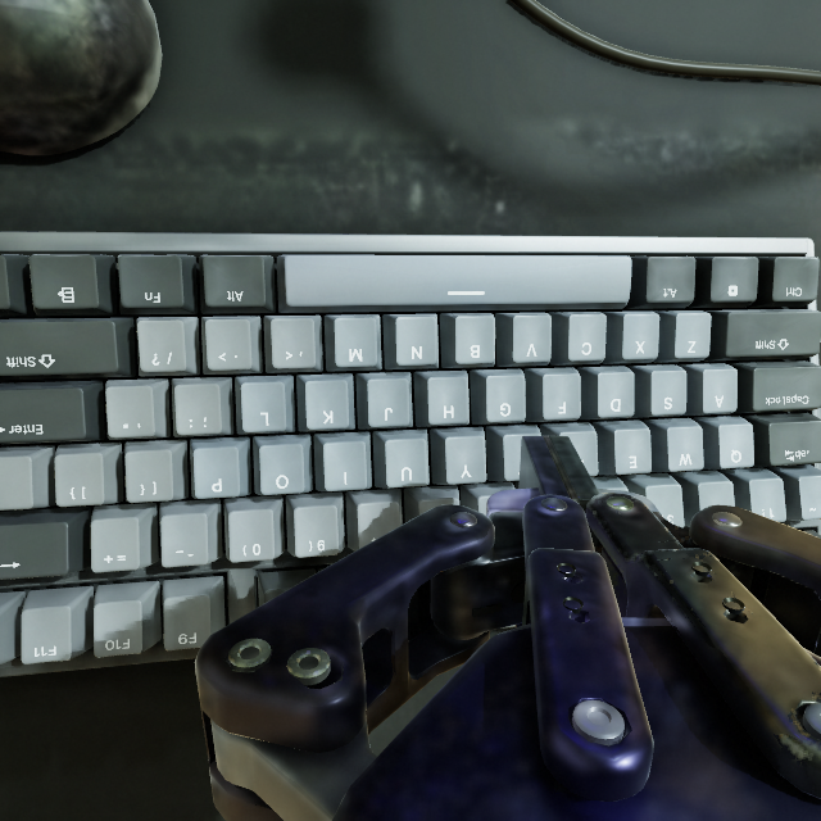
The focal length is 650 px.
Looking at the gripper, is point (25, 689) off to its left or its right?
Left for point (25, 689).
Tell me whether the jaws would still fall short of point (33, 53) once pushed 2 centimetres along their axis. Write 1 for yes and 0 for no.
1
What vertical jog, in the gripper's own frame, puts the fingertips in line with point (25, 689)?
Shift 8.9 centimetres down.
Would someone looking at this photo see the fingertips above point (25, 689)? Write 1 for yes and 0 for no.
1.
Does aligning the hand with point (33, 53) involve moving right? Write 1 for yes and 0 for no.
0
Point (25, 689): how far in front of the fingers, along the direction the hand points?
1.3 centimetres or so.
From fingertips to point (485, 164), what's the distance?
It measures 12.4 centimetres.
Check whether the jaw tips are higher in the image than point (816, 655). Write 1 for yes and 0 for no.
1.
